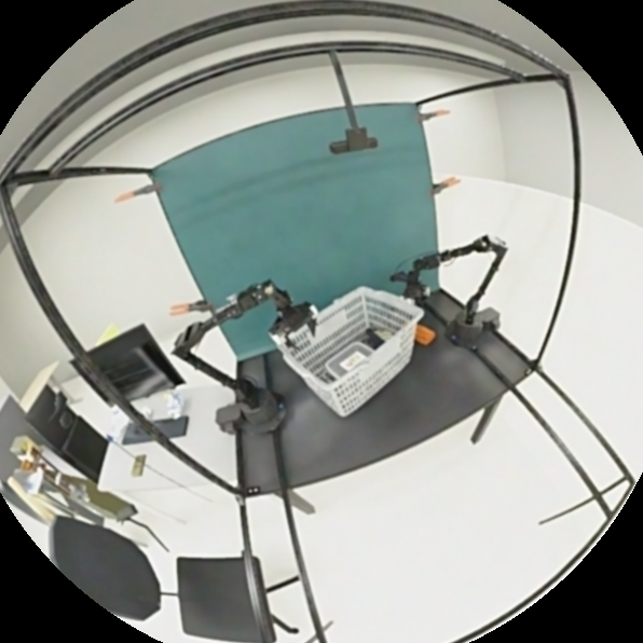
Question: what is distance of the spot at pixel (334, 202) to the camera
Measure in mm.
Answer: 961

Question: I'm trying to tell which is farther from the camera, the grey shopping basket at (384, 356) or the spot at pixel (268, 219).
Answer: spot at pixel (268, 219)

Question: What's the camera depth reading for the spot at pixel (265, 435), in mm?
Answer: 863

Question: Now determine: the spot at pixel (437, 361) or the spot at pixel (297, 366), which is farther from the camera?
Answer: spot at pixel (437, 361)

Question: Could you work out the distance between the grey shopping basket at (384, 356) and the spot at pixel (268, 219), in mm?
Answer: 688

